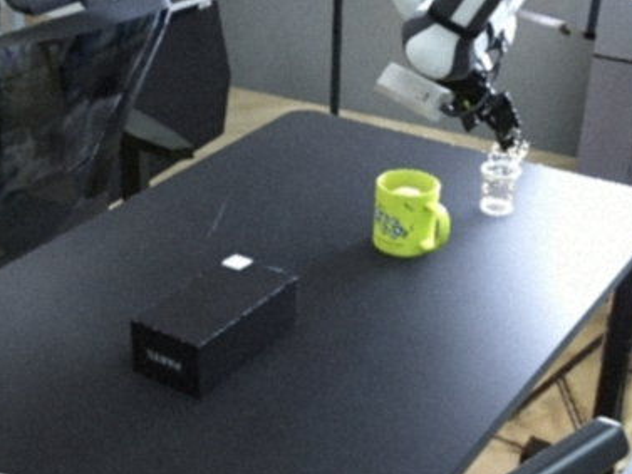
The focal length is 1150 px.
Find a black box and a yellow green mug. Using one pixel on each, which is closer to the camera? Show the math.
Black box: pixel (227, 300), depth ≈ 134.5 cm
Yellow green mug: pixel (394, 210), depth ≈ 156.4 cm
Comparison: 134.5 < 156.4
Answer: black box
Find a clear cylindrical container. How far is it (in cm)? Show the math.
Pixel: (505, 176)
Opposite edges: (500, 161), (500, 214)
Span in pixels = 214 − 161 = 53 px
Physical span ≈ 8.3 cm
Depth = focal length × physical span ÷ span in pixels = 1150 × 8.3 ÷ 53 = 180.1 cm
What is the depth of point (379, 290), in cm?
151.3
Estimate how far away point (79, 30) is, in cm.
179.2
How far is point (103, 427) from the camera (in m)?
1.244
